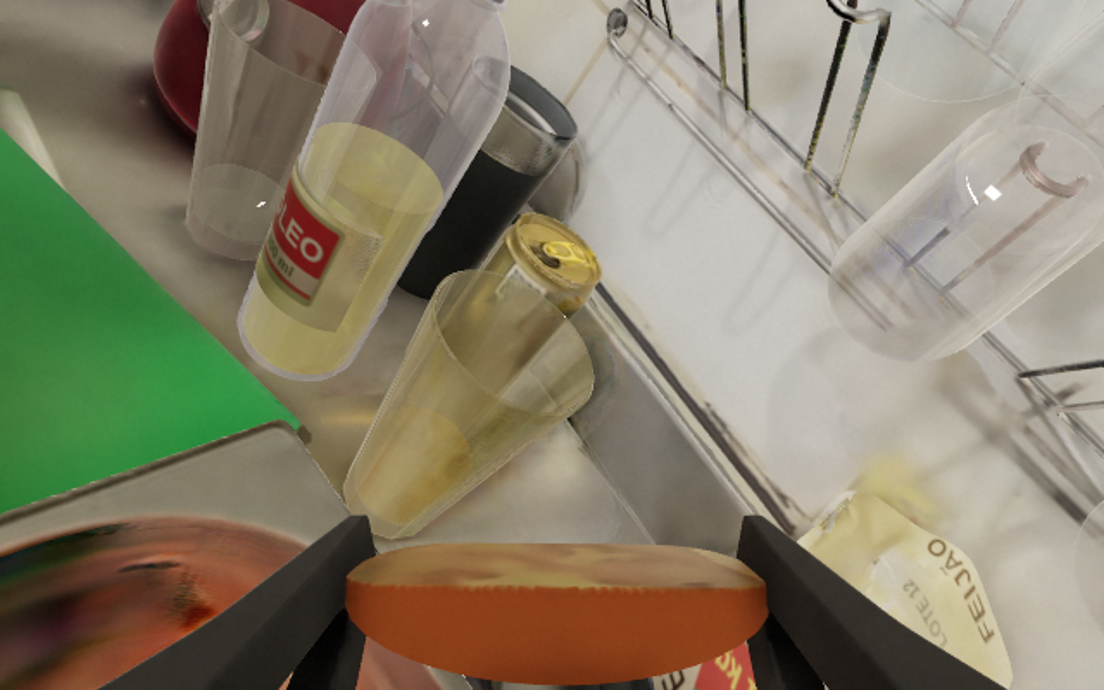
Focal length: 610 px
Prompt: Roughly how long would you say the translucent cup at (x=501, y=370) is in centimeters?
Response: 13.7 cm

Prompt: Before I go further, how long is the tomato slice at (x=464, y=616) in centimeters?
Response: 6.1 cm

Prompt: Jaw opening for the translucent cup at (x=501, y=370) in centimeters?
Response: 7.1 cm

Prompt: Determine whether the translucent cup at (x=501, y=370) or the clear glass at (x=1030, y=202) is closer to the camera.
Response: the clear glass

